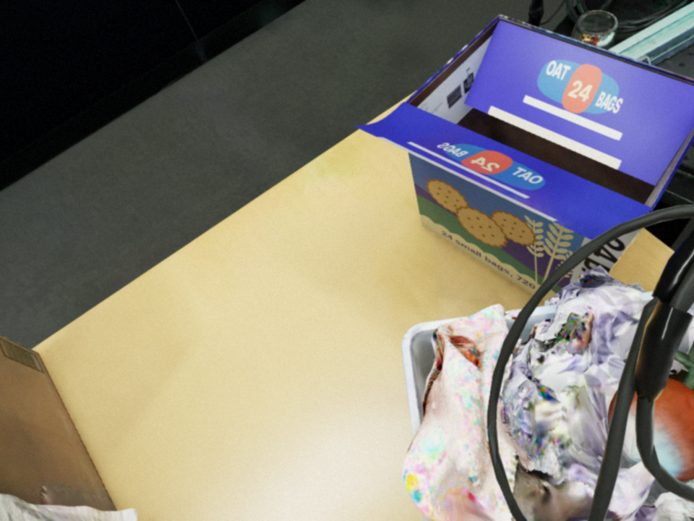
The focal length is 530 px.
(1) The spot at (296, 393) and the blue open cardboard box @ (500, 162): which is further from the camera?
Solution: spot at (296, 393)
(2) Let me check the distance from the orange-red toy vegetable @ (675, 413) to the spot at (616, 127). Answer in centimetres. Number only.
Solution: 28.1
(3) What's the range from the camera to the orange-red toy vegetable @ (675, 413) (centimetres)? Number only.
Solution: 40.6
(4) Judging from the image, how far is the spot at (285, 489) from the blue open cardboard box @ (500, 162) (centimetres)? Number only.
Solution: 43.3
(5) Is the spot at (127, 463) further back in the scene than the spot at (489, 319)? (Y/N)
Solution: Y.
(6) quick q: the spot at (262, 242) under 130 centimeters from the cam? (Y/N)
Solution: Y.
(7) From the camera's point of view, which is nearer: the spot at (616, 127) or the spot at (334, 196)?
Solution: spot at (616, 127)
